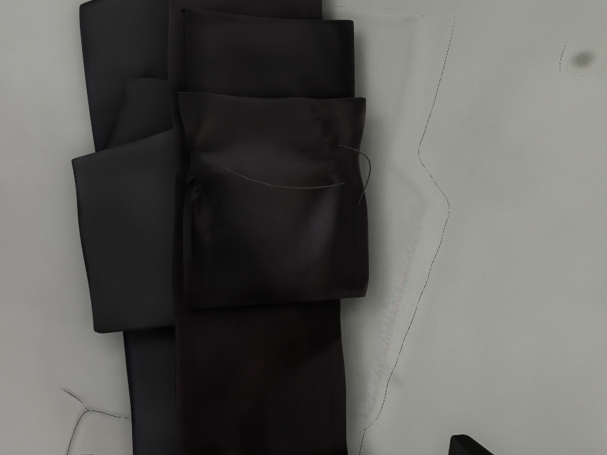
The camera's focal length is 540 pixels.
- From where this photo was taken, how far away is the spot at pixel (350, 370)?
- roughly 6.1 inches
- From where this photo was taken, how far away is the spot at pixel (63, 92)?
- roughly 7.1 inches
- From where this photo was taken, how far away is the spot at pixel (60, 367)?
- roughly 7.2 inches
- From where this photo was taken, how far away is the spot at pixel (389, 252)?
- roughly 5.9 inches
- From where this photo was taken, how far away is the spot at pixel (24, 1)?
- roughly 7.3 inches
- From where this photo was taken, how far away is the spot at pixel (329, 350)?
- roughly 5.7 inches
- Depth to the spot at pixel (246, 84), please.
- roughly 5.5 inches
